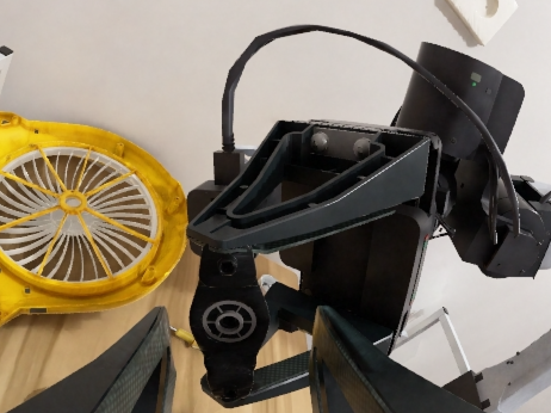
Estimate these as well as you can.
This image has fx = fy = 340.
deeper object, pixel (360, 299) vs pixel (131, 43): pixel (131, 43)
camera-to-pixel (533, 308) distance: 78.9 cm
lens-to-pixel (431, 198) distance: 13.6 cm
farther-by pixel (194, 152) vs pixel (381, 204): 31.0 cm
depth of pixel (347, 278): 15.6 cm
